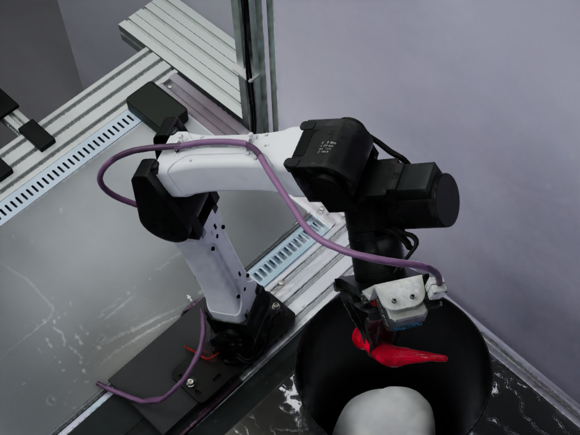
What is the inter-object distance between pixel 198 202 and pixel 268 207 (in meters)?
0.47

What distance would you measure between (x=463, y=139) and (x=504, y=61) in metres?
0.18

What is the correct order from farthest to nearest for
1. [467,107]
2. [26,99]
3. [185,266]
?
[26,99] > [185,266] > [467,107]

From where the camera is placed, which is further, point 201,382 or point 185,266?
point 185,266

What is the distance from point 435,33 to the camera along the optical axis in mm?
1233

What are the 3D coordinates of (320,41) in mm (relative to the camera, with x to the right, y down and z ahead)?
(44, -249, 1441)

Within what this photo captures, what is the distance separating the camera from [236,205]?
167.7 centimetres

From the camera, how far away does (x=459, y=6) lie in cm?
116.8

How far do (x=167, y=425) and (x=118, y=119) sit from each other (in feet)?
1.93

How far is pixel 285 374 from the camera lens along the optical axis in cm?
152.1

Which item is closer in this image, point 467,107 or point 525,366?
point 467,107

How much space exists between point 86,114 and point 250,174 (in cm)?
79.1

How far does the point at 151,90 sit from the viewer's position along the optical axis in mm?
1775

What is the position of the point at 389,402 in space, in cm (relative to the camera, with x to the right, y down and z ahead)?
(13.1, 24.2, 133.5)

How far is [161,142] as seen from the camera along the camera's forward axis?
120.3cm

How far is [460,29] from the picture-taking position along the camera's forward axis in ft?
3.92

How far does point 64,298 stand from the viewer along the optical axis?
1586 millimetres
